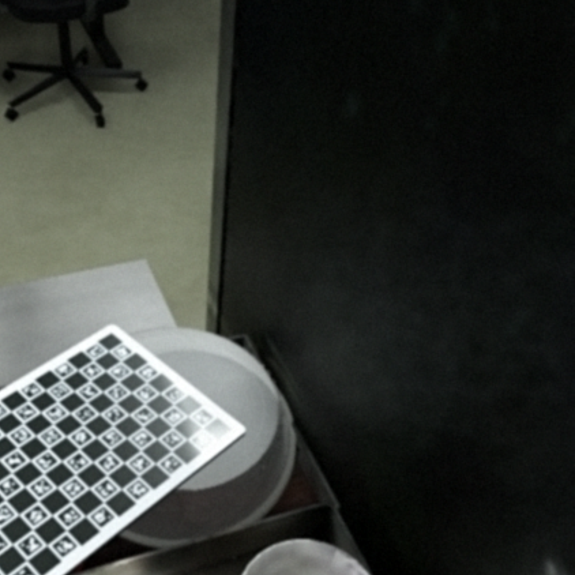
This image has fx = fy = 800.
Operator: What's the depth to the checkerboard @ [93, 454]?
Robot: Approximately 0.723 meters.
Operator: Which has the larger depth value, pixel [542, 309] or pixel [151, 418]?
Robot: Pixel [151, 418].
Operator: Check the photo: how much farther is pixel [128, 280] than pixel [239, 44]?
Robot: Approximately 0.263 meters.
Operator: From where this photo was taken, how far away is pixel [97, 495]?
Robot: Approximately 0.691 meters.
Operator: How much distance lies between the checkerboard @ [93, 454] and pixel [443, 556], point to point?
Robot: Approximately 0.315 meters.
